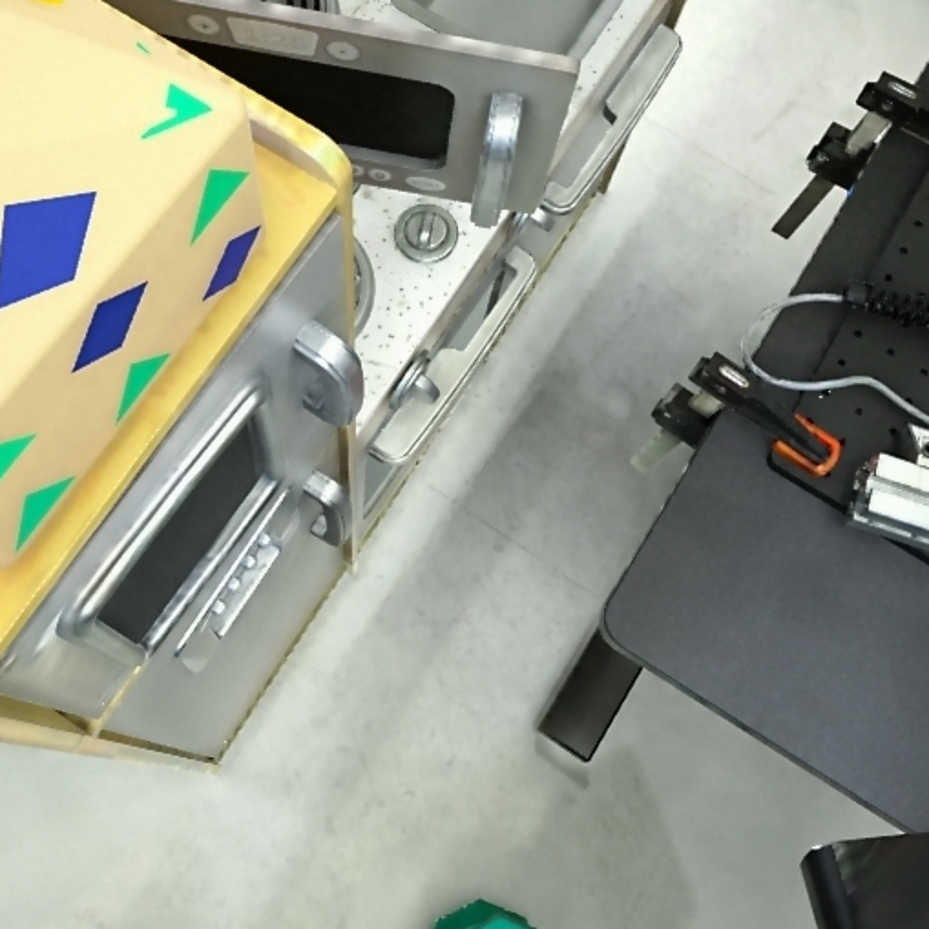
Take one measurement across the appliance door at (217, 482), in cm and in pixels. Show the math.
Physical size ~ 24.8 cm
Edge pixels: (51, 707), (346, 310)
Apparent size = sqrt((346 - 51)**2 + (707 - 310)**2) = 495 px
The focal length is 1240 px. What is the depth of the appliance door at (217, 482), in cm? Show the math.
Depth = focal length * physical size / apparent size = 1240 * 24.8 / 495 = 62.1 cm
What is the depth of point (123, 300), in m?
0.42
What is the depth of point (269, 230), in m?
0.54
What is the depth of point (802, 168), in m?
1.72
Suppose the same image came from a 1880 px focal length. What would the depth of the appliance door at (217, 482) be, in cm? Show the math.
Depth = focal length * physical size / apparent size = 1880 * 24.8 / 495 = 94.2 cm
